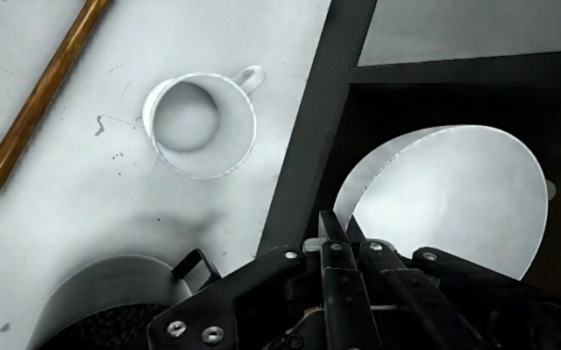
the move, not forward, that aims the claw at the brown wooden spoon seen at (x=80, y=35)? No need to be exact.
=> 7 inches to the left, 4 inches up
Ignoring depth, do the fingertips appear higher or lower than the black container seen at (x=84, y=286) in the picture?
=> higher
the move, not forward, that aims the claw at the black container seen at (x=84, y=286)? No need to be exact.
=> 7 inches to the left, 2 inches down
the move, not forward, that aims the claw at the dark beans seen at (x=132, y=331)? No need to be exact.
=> 6 inches to the left, 6 inches down
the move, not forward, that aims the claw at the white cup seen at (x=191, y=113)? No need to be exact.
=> 4 inches to the left, 2 inches up
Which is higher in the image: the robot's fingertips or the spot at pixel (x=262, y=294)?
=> the robot's fingertips
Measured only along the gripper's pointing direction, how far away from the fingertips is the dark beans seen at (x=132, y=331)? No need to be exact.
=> ~4 inches
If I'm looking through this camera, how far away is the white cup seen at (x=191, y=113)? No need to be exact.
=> ~11 inches
